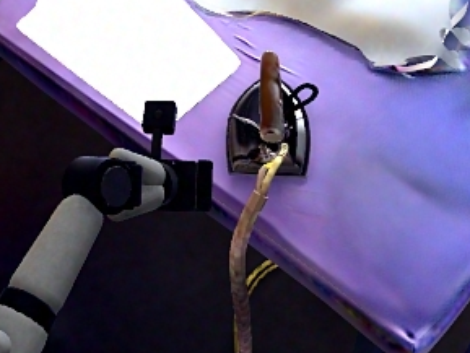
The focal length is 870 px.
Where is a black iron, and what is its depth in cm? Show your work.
Position in the image: (267, 124)
Edges: (227, 118), (310, 128)
Apparent size = sqrt((310 - 227)^2 + (128 - 118)^2) = 84 px
True size ≈ 14.2 cm
Distance from the camera = focal length * true size / apparent size = 870 * 14.2 / 84 = 147.1 cm
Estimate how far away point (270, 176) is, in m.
1.300
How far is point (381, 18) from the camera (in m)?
1.558
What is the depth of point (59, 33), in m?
1.672
